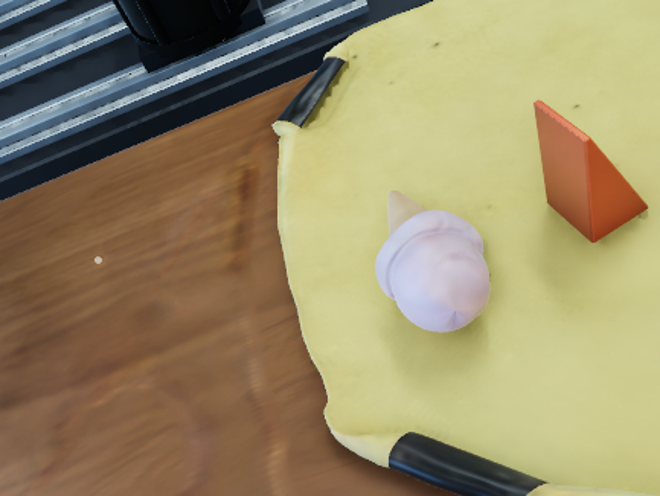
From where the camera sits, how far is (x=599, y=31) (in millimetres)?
404

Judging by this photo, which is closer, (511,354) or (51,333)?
(511,354)

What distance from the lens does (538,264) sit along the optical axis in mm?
332

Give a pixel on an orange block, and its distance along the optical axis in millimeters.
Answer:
(604, 205), 316 millimeters

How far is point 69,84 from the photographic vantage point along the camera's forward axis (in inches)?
24.45

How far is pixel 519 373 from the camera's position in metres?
0.30

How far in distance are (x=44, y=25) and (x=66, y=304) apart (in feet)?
1.23

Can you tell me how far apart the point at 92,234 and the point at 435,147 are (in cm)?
18.0

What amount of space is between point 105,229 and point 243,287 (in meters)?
0.10

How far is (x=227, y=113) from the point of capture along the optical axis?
452mm

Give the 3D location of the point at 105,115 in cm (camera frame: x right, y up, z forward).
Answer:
(-15.6, 9.2, 57.2)

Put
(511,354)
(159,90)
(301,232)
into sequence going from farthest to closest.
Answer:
(159,90) → (301,232) → (511,354)

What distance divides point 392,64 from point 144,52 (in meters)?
0.20

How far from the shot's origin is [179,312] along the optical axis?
0.37 metres

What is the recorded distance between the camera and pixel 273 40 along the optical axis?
56.5 centimetres

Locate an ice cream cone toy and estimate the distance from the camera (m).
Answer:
[415, 258], 0.300 m

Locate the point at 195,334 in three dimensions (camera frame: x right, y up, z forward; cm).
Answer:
(-6.0, -3.9, 36.3)

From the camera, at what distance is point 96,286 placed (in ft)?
1.31
